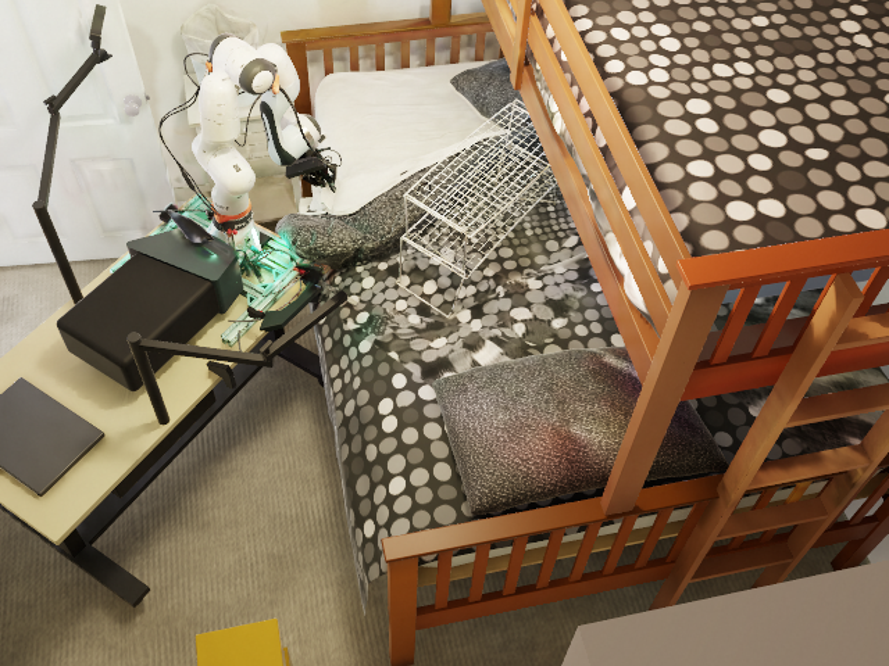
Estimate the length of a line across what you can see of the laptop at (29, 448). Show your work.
True size ≈ 24.6 cm
Edge pixels: (11, 475), (61, 403)
Size in the image = √((61 - 11)² + (475 - 403)²) = 88 px
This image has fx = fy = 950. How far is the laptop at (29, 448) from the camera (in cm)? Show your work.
Depth = focal length × true size / size in the image = 950 × 24.6 / 88 = 265.6 cm
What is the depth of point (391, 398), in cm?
279.0
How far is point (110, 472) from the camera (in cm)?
263.3
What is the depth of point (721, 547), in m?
2.889
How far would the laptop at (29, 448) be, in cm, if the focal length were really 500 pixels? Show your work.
Depth = focal length × true size / size in the image = 500 × 24.6 / 88 = 139.8 cm
